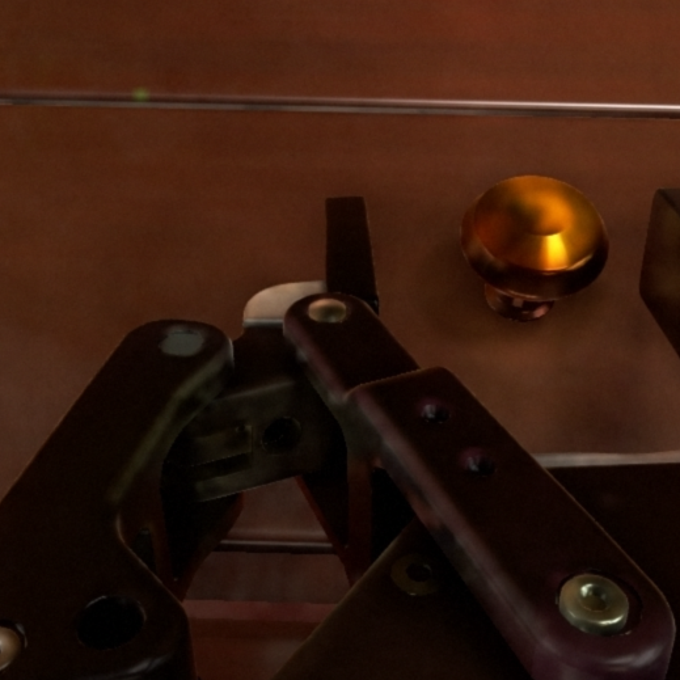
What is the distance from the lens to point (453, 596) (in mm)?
84

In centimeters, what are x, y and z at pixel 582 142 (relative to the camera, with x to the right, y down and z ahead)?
(5.3, -4.3, 20.5)

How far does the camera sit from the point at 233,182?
0.199 meters

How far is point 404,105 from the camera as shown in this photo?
0.213 metres

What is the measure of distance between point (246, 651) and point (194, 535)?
2.6 centimetres

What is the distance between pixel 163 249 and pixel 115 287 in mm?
12

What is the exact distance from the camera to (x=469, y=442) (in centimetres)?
9.2

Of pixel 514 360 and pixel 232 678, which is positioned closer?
pixel 232 678

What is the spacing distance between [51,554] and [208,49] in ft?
0.532

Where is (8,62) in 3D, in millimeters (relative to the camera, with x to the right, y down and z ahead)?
(-77, -64, 219)

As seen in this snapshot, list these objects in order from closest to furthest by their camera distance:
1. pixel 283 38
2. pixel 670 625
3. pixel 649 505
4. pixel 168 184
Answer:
1. pixel 670 625
2. pixel 649 505
3. pixel 168 184
4. pixel 283 38

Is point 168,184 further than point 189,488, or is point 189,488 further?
point 168,184

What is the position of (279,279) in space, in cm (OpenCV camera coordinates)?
(-1.2, -1.2, 18.5)

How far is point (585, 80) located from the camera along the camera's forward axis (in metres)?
0.216

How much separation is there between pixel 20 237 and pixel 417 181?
0.082 metres

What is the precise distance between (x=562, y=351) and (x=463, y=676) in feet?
0.351

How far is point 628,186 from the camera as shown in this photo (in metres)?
0.198

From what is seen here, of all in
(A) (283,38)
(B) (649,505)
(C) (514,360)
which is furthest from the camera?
(A) (283,38)

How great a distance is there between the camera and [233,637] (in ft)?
0.453

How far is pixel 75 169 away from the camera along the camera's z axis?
0.201 m

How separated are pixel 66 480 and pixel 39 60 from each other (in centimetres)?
15.4

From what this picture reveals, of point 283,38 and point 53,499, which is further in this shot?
point 283,38

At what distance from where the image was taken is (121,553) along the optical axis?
85 millimetres
